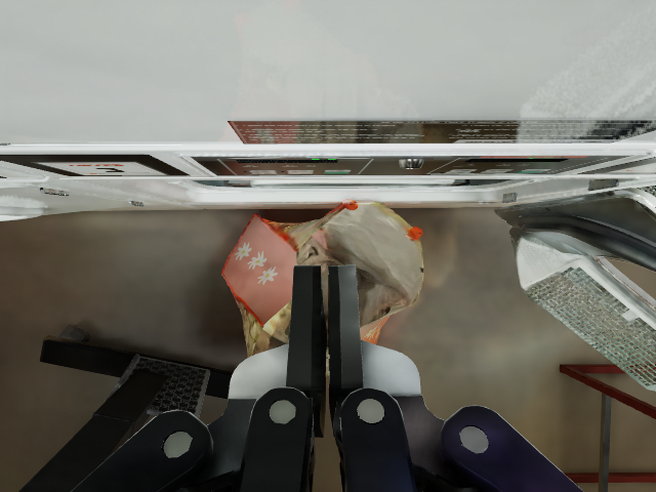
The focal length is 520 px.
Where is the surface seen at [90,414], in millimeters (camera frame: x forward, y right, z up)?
(1448, -664, -472)

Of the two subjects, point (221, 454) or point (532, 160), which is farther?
point (532, 160)

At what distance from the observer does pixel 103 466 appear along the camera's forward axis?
90 millimetres

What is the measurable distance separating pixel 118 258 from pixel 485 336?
1057mm

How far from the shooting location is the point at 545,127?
0.278 m

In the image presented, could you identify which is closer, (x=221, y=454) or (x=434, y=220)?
(x=221, y=454)

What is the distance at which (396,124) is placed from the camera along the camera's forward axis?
0.266 meters

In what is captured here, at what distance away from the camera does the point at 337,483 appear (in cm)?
148.3

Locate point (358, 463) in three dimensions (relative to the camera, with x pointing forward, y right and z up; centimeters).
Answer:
(9.1, 0.5, -3.8)

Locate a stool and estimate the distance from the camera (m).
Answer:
(583,478), 1.489 m

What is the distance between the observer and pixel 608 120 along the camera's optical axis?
26.1cm

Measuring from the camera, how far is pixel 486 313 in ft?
4.849

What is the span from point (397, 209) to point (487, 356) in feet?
1.624

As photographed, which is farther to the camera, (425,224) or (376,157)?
(425,224)

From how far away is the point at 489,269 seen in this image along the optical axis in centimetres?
147.3

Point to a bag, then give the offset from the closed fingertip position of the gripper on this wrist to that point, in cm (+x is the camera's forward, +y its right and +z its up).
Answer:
(270, 256), offset (109.4, -13.8, -1.4)

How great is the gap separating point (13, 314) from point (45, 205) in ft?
2.592

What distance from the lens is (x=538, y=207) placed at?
0.829m
